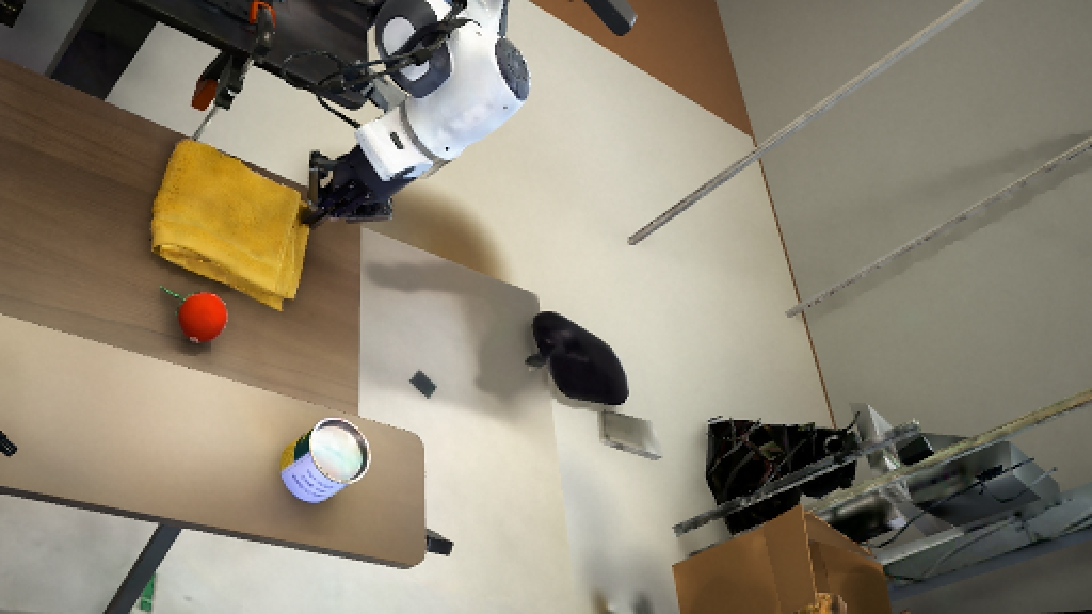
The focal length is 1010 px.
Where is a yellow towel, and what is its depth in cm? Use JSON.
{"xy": [235, 216], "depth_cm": 120.6}
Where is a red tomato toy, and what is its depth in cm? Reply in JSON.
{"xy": [210, 322], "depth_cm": 108.7}
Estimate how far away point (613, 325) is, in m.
2.914
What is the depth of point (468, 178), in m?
2.780
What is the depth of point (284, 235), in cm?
124.3
